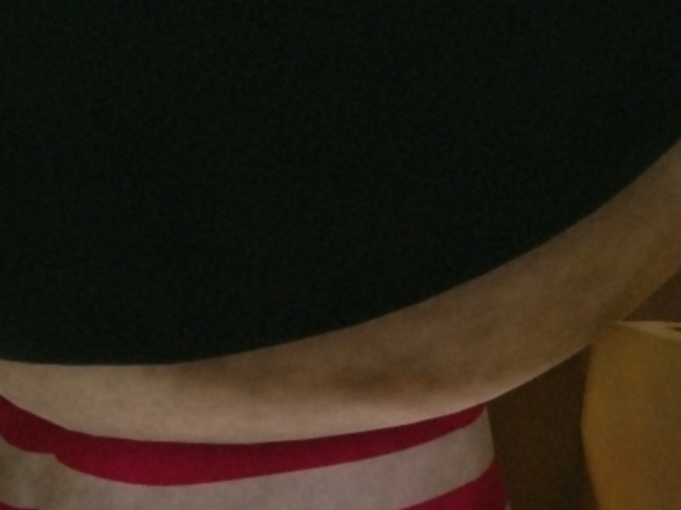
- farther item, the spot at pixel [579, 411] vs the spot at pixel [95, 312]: spot at pixel [579, 411]
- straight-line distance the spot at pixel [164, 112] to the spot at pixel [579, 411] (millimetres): 129
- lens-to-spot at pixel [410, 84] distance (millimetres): 73
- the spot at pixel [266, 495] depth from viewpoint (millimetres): 96
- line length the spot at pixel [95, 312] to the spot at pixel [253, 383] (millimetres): 15
